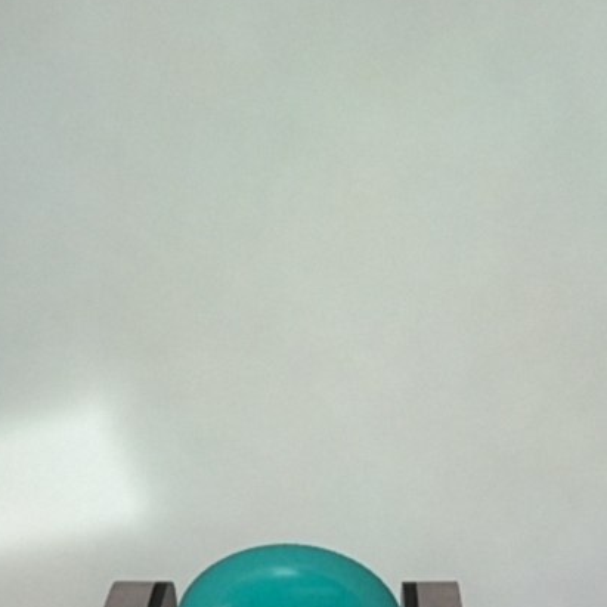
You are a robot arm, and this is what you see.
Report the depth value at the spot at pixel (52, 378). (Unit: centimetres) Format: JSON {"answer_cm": 16.9}
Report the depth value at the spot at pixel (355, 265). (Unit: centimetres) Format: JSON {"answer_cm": 15.7}
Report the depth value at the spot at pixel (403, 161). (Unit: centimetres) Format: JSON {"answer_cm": 14.9}
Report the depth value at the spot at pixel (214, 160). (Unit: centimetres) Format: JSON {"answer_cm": 15.1}
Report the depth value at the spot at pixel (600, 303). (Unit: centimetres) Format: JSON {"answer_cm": 15.7}
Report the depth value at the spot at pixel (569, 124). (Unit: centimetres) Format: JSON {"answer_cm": 14.5}
